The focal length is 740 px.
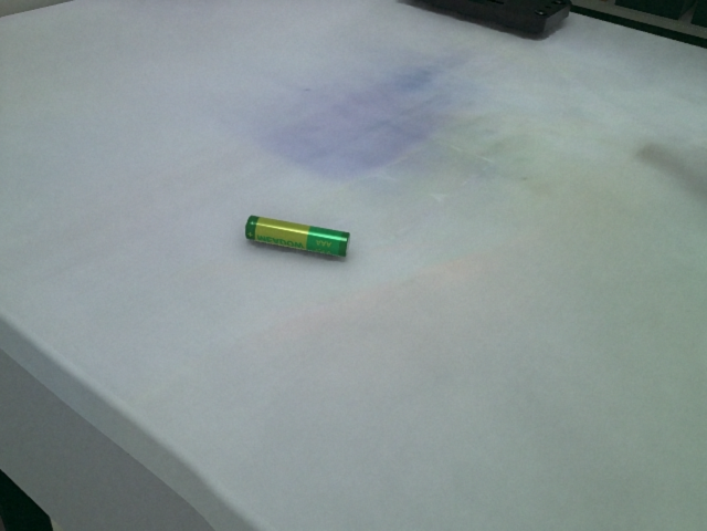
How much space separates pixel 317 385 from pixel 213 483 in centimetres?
5.0

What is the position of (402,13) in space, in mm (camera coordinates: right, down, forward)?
(38, -194, 568)

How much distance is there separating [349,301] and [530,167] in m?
0.152

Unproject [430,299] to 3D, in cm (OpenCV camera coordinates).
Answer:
(3.0, 1.3, 28.7)

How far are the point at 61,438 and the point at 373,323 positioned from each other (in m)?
0.130

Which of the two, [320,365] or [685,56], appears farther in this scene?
[685,56]

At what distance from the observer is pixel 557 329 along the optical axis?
10.99 inches

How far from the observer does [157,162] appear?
35.4 centimetres

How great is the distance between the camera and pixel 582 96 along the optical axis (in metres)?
0.466

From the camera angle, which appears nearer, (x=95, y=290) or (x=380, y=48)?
(x=95, y=290)

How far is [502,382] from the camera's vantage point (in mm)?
254

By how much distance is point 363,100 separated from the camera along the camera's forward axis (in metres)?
0.433

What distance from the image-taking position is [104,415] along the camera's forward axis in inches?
9.43

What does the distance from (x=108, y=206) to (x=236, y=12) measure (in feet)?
0.885

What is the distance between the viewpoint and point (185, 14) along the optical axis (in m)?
0.524

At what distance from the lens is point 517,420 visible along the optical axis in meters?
0.240
